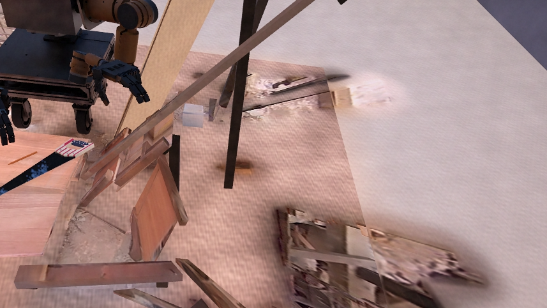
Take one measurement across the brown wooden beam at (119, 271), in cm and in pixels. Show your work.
Real span: about 64.4 cm
Endpoints: (15, 277), (178, 269)
Apparent span = sqrt((178 - 15)^2 + (277 - 269)^2) = 163 px
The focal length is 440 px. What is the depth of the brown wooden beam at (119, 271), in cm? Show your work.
Distance from the camera = focal length * real span / apparent span = 440 * 64.4 / 163 = 173.8 cm
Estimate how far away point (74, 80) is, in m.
2.06
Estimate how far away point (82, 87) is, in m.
2.31
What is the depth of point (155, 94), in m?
2.47
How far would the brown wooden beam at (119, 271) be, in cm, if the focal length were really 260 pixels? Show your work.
Distance from the camera = focal length * real span / apparent span = 260 * 64.4 / 163 = 102.7 cm
